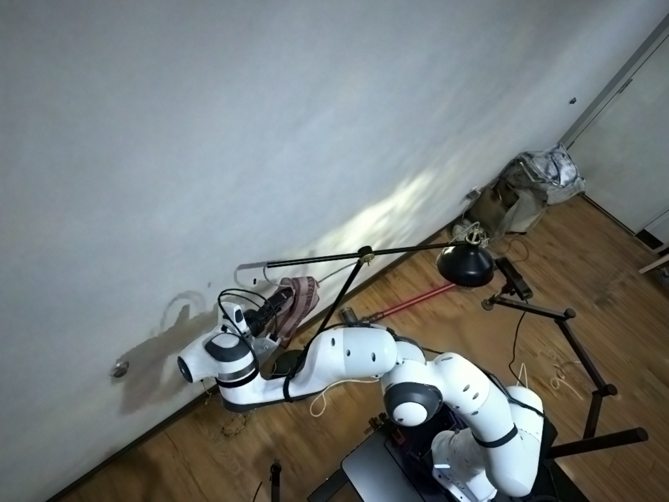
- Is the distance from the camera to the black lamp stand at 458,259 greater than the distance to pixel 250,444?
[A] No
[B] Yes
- [A] No
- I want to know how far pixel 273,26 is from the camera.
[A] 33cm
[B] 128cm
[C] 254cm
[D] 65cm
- [D] 65cm
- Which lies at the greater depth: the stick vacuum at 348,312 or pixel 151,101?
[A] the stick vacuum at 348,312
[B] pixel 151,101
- [A] the stick vacuum at 348,312
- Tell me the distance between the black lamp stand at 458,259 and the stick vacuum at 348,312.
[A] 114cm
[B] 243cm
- [A] 114cm
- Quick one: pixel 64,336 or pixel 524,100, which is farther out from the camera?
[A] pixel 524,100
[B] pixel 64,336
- [A] pixel 524,100
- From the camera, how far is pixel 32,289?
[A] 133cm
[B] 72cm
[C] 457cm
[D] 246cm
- [B] 72cm
